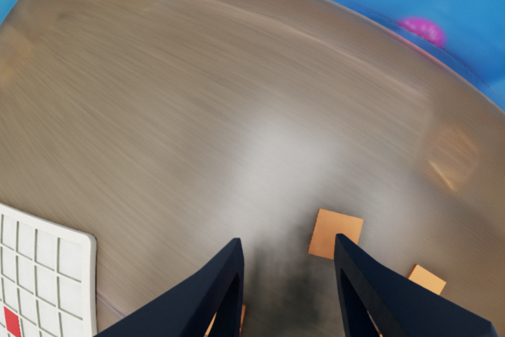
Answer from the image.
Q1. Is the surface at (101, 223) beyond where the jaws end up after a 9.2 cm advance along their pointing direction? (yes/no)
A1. No

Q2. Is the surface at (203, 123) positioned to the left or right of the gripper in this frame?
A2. Left

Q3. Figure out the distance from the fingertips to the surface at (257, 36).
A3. About 13.7 cm

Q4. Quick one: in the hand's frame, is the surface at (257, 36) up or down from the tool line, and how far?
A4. Up: 8.4 cm

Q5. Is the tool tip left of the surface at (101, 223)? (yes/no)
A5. No

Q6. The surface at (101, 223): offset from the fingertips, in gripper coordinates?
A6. Left: 12.4 cm / down: 2.1 cm / forward: 3.8 cm

